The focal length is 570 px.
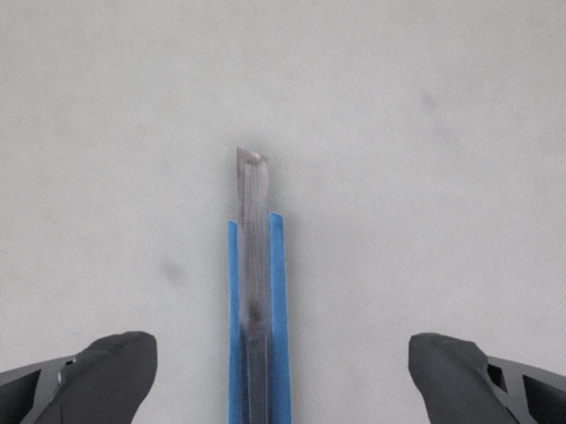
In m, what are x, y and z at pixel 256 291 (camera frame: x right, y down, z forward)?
(-0.008, 0.025, 0.177)

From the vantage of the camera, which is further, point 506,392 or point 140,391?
point 140,391

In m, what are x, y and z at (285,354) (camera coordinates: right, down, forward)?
(0.001, 0.044, 0.174)

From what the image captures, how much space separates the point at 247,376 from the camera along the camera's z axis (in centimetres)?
17.7

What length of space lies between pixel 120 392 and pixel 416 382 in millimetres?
56

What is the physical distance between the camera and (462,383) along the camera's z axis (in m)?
0.088

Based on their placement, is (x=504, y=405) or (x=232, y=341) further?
(x=232, y=341)

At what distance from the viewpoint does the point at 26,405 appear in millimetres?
86

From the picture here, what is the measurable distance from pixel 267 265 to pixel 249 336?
0.89 inches

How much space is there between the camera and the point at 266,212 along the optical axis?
17.7cm

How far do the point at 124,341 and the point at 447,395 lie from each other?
0.056 metres

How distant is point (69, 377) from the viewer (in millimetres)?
82

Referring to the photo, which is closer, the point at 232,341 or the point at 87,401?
the point at 87,401

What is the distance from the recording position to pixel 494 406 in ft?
0.246

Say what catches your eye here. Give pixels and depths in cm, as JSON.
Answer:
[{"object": "blue box cutter", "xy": [265, 301], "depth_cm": 17.7}]

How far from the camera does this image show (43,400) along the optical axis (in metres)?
0.075

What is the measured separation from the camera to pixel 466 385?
0.282ft

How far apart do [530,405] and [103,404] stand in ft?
0.215
